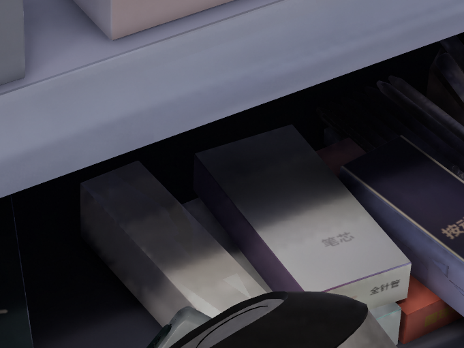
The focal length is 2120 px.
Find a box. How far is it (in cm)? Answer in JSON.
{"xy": [352, 255], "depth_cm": 122.4}
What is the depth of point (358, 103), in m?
1.401
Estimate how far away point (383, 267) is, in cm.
121.7
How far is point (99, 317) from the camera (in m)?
1.261
